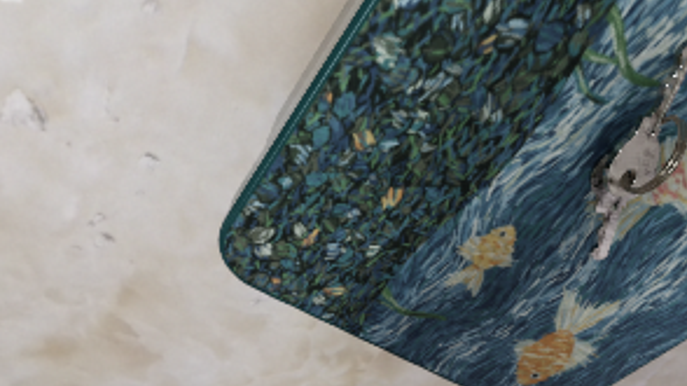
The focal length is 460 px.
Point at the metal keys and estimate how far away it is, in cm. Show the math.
Pixel: (608, 176)
Endpoints: (626, 135), (675, 170)
Apparent size = √((675 − 626)² + (170 − 135)²) = 60 px
Actual size ≈ 1.1 cm
Distance from the camera = focal length × actual size ÷ apparent size = 460 × 1.1 ÷ 60 = 8.4 cm
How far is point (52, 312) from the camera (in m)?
0.22
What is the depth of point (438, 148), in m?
0.10
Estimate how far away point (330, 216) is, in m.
0.10
